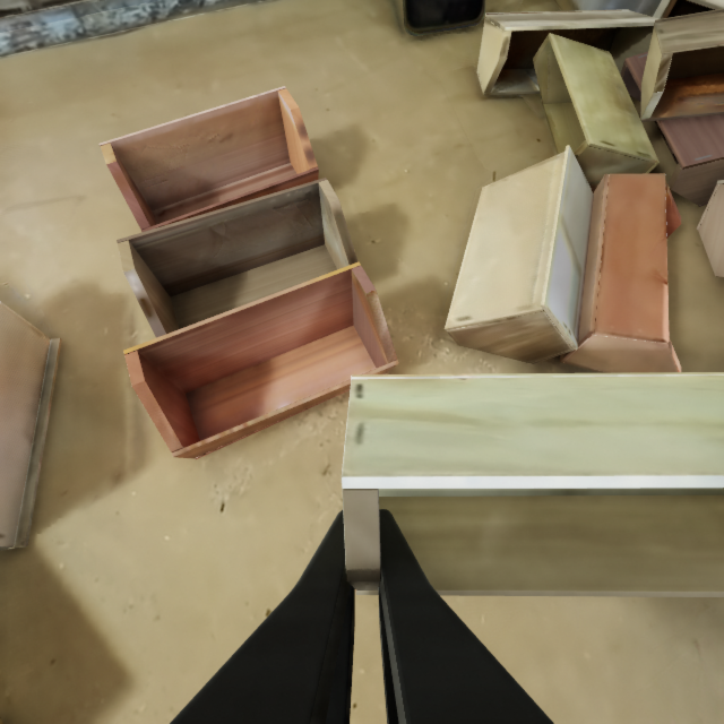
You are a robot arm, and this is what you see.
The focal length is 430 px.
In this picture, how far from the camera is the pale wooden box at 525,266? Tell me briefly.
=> Its depth is about 24.2 cm.
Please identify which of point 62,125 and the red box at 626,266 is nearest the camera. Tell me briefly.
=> The red box at 626,266 is the nearer one.
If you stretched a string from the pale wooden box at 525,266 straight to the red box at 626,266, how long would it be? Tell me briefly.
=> About 5.8 cm, straight-line.
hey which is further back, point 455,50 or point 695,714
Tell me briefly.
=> Point 455,50 sits farther back.
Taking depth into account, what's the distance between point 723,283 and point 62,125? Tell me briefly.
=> I'd say 52.1 cm.
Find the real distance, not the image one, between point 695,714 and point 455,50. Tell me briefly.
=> Roughly 50.3 cm in a straight line.
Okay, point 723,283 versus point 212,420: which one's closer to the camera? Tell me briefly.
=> Point 212,420, it seems.
